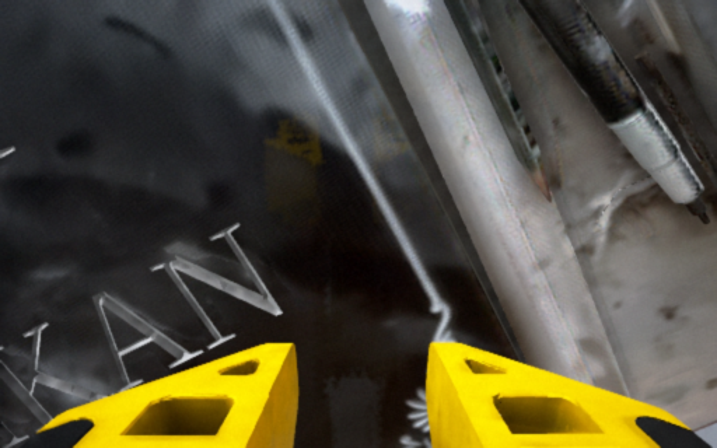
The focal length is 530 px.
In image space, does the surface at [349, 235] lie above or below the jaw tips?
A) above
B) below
A) above
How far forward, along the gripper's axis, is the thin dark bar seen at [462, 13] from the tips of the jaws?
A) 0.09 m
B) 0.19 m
A) 0.09 m
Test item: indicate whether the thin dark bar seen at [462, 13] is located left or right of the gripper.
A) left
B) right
B) right
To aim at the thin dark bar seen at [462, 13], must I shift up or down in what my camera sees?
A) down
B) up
B) up
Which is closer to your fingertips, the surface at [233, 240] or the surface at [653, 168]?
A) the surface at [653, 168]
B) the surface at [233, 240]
B) the surface at [233, 240]
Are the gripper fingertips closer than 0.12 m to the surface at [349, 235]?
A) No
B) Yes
B) Yes
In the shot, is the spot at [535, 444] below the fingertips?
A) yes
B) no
A) yes
